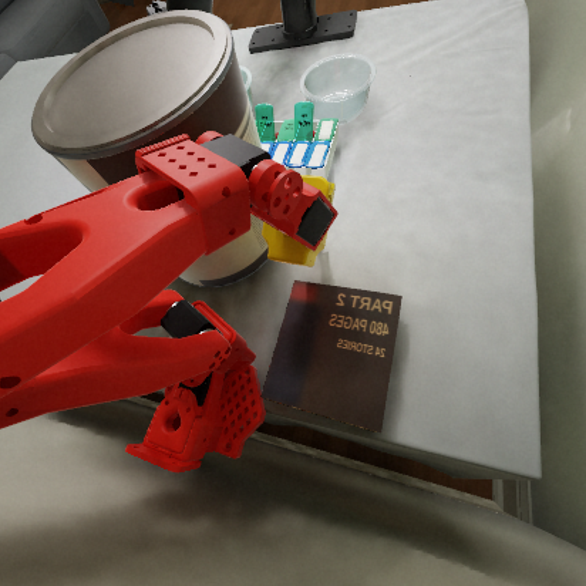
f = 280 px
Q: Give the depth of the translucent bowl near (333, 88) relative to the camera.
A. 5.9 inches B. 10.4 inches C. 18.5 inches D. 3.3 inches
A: C. 18.5 inches
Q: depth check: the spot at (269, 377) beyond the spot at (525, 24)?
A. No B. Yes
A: A. No
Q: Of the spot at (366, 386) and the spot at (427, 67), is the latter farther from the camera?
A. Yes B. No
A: A. Yes
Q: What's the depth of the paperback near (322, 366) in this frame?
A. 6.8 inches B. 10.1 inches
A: B. 10.1 inches
